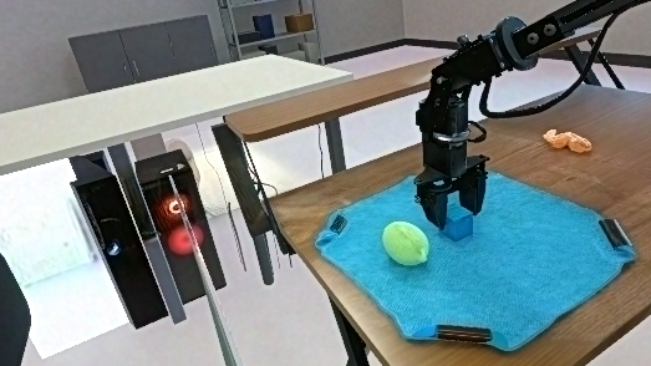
What's the camera's distance to the blue block?
A) 1748 mm
B) 461 mm
C) 897 mm
D) 3403 mm
B) 461 mm
Find the true width of the green lime.
A) 193 mm
B) 389 mm
C) 95 mm
D) 47 mm
D) 47 mm
Give the depth of the green lime relative to the camera.
A) 418 mm
B) 205 mm
A) 418 mm
